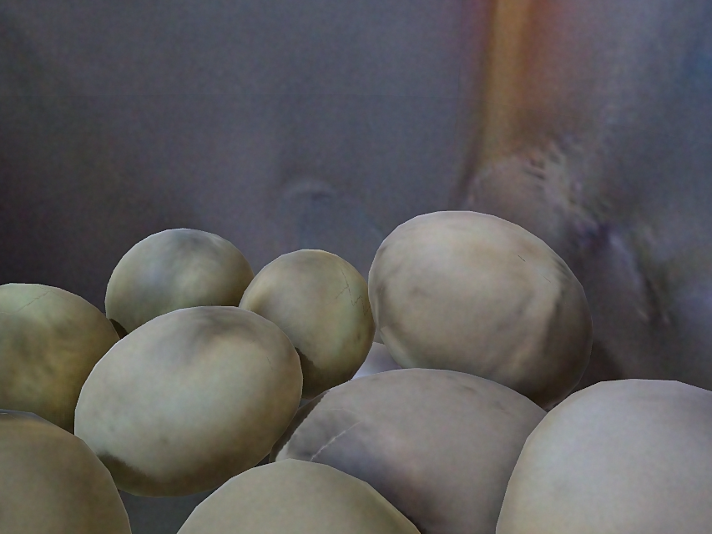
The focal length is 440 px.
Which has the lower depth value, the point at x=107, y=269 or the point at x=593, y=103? the point at x=593, y=103
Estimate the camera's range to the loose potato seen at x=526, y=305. 7.8 cm
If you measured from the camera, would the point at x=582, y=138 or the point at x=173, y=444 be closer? the point at x=173, y=444
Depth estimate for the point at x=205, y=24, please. 12.9 cm
